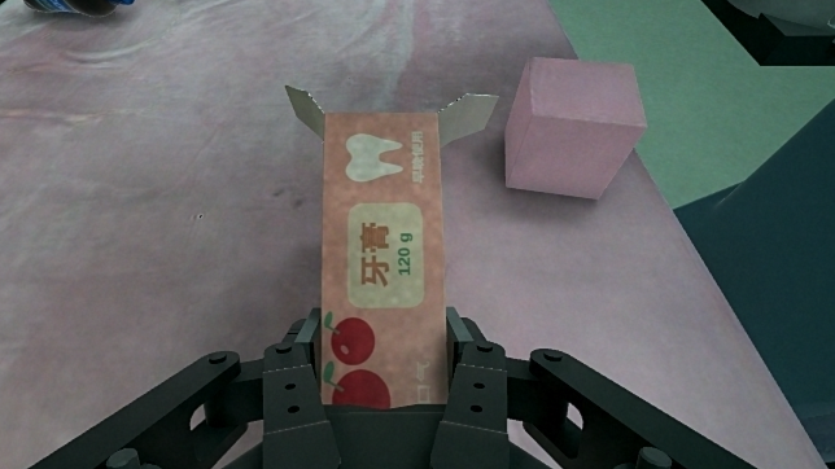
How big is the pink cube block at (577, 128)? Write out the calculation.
Actual size: about 9.7 cm
Edge pixels: (507, 122), (642, 134)
Apparent size = sqrt((642 - 507)^2 + (134 - 122)^2) = 136 px
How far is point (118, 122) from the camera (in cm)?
34.3
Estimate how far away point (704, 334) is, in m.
0.22
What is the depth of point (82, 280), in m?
0.25
